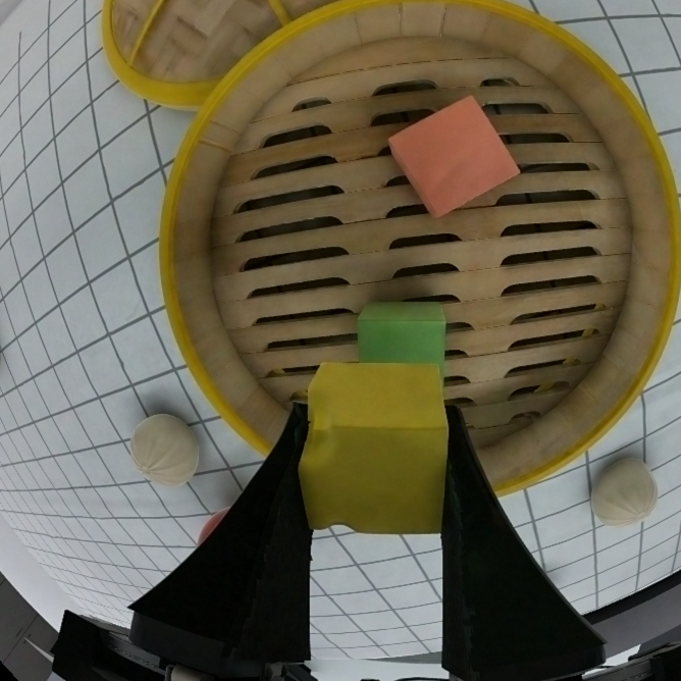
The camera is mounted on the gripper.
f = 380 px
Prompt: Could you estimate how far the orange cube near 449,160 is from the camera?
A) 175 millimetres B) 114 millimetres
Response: B

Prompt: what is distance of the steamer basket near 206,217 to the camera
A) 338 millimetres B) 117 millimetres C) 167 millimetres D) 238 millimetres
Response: C

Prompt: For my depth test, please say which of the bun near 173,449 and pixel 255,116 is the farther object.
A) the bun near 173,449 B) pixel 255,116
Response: A

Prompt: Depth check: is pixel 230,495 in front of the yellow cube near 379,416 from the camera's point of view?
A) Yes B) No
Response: B

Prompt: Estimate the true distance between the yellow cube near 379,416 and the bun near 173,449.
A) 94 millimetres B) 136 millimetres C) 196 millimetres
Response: C

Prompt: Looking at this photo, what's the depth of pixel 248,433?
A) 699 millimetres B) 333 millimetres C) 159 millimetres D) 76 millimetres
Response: C

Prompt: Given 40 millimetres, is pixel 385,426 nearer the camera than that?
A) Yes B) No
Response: B

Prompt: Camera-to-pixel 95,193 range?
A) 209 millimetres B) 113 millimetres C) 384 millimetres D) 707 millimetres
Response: A

